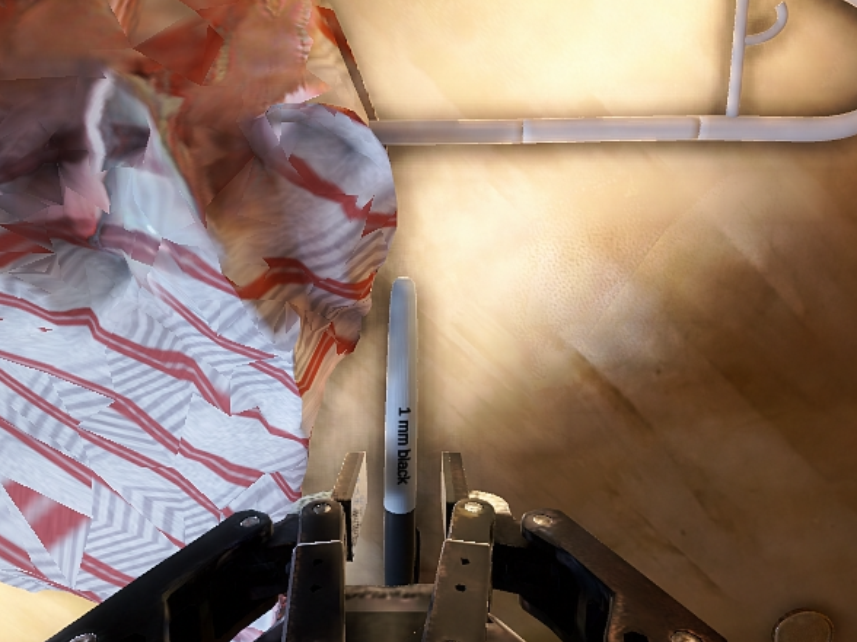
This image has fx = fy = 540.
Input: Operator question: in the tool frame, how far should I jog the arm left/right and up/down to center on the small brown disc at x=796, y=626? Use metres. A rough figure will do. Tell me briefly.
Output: You'd move 0.16 m to the right and 0.07 m down.
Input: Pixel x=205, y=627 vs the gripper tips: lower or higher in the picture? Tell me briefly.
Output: In the picture, pixel x=205, y=627 appears lower than the gripper tips.
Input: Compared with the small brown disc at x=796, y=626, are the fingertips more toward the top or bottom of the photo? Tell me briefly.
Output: The fingertips are nearer the top of the photo than the small brown disc at x=796, y=626.
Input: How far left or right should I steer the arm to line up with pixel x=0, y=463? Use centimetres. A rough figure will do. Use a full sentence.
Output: The arm's lateral step to align the jaws with pixel x=0, y=463 is 15 cm to the left.
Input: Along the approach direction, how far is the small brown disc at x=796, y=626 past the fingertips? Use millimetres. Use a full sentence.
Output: The small brown disc at x=796, y=626 lies ahead of the gripper tips, along the gripper axis, by 7 mm.
